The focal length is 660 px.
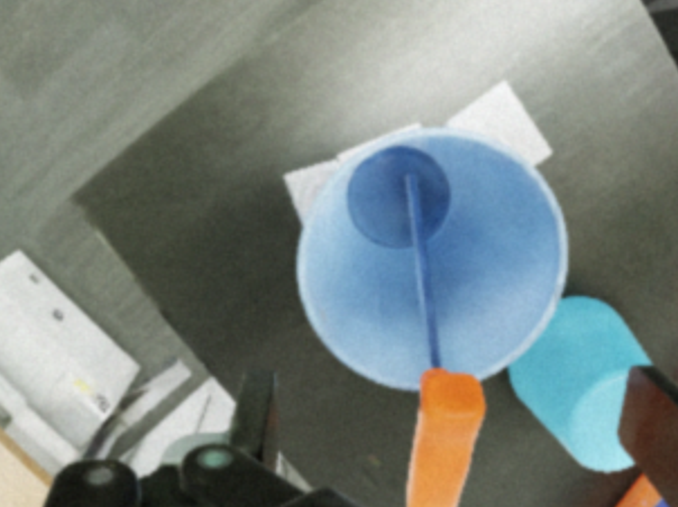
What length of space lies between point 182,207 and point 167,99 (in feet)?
3.30

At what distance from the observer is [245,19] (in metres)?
1.23

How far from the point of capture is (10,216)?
132.2 cm

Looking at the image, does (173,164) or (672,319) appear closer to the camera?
(173,164)

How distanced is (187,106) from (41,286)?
45.03 inches

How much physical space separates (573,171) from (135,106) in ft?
3.62

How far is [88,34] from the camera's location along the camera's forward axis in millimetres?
1229

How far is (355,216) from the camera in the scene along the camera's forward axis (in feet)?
1.12

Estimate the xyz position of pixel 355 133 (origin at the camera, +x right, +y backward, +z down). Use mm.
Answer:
(9, -334, -62)

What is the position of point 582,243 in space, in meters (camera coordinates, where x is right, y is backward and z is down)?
(0.136, -0.350, -0.007)

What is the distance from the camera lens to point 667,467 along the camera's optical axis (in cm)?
12.6

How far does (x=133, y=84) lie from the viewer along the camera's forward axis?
1.26m

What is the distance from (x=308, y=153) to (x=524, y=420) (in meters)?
0.20

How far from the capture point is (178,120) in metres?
0.33

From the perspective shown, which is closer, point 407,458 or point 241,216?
point 241,216

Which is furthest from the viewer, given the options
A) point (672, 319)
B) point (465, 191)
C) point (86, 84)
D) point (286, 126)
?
point (86, 84)

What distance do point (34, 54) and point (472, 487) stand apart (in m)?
1.25

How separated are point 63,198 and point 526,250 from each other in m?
1.26

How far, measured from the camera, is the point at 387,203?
0.34m

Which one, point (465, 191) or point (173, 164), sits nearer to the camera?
point (465, 191)

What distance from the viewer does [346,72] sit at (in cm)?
32.6

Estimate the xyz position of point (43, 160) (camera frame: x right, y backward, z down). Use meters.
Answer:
(-0.625, -1.293, -0.206)

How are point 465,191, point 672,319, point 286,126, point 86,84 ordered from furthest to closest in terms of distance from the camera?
point 86,84 > point 672,319 > point 286,126 > point 465,191
